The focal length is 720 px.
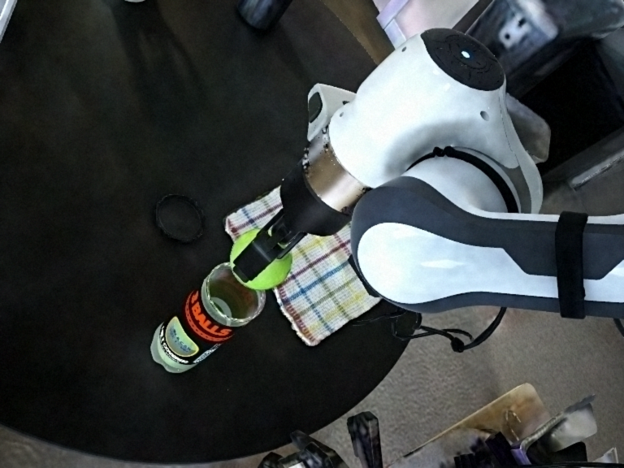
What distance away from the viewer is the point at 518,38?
2276 mm

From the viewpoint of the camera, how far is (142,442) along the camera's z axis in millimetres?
927

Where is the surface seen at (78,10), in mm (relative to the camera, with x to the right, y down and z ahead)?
(-386, -369, 1189)

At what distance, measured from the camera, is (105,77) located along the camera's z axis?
115.5 cm

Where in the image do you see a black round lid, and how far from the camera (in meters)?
[184, 222], 1.105 meters

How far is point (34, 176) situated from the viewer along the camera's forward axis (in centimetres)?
101.8

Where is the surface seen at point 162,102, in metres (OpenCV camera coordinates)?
(-0.247, -0.217, 1.191)

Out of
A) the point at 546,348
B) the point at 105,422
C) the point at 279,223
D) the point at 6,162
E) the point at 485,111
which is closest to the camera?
the point at 485,111

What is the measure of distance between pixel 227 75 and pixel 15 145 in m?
0.411

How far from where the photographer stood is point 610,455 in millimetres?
989

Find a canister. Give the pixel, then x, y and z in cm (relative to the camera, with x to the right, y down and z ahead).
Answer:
(198,319), at (-13.4, 10.1, 84.8)

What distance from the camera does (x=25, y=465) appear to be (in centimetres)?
154.2

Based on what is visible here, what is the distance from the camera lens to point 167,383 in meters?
0.979

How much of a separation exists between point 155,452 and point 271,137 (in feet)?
1.922

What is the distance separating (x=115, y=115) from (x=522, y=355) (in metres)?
1.774

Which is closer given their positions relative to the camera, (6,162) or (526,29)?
(6,162)

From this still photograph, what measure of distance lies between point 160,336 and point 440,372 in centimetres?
145.7

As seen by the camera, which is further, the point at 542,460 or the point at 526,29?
the point at 526,29

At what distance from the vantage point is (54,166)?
1.039 metres
